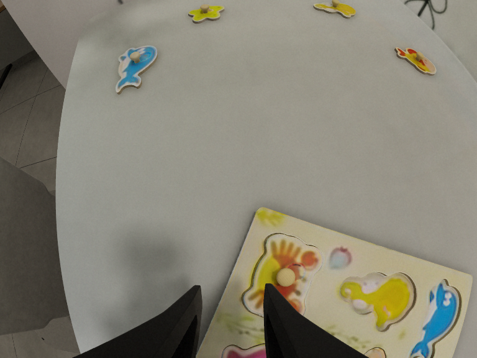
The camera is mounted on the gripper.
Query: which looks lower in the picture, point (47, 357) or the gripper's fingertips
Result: Point (47, 357) is lower in the picture.
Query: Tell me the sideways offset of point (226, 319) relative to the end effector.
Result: 0.5 centimeters left, roughly.
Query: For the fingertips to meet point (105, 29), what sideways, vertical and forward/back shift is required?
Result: About 20.0 centimeters left, 22.3 centimeters up and 23.0 centimeters forward.
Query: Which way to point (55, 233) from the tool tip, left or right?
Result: That's left.
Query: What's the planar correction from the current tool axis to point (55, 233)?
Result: Aligning the claw with point (55, 233) in gripper coordinates takes 23.7 centimeters left and 5.1 centimeters down.
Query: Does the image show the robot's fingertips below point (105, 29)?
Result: Yes.
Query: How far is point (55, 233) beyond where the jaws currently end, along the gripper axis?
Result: Around 12.3 centimeters to go.
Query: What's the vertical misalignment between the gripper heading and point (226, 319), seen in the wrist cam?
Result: It's 4.3 centimeters down.
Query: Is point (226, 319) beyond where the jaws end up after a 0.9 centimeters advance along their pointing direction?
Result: yes
